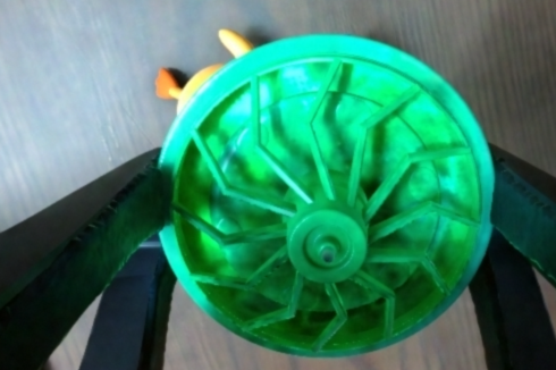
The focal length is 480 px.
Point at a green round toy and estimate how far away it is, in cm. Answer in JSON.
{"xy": [331, 201], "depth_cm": 6.0}
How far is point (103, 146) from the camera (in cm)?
26.2
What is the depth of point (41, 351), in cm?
4.1
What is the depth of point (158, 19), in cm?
25.0
